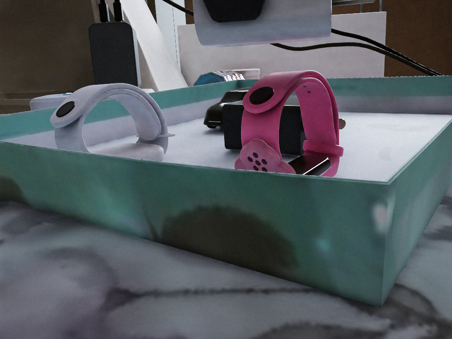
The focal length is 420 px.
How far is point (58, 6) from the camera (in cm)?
70.9
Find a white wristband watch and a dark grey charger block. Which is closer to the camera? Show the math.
White wristband watch: at (74, 111), depth ≈ 19.0 cm
Dark grey charger block: at (110, 53), depth ≈ 41.3 cm
Depths: 19.0 < 41.3
Answer: white wristband watch
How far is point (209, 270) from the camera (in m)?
0.12
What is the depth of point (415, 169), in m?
0.11
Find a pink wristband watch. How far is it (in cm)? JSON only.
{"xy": [264, 117], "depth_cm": 14.7}
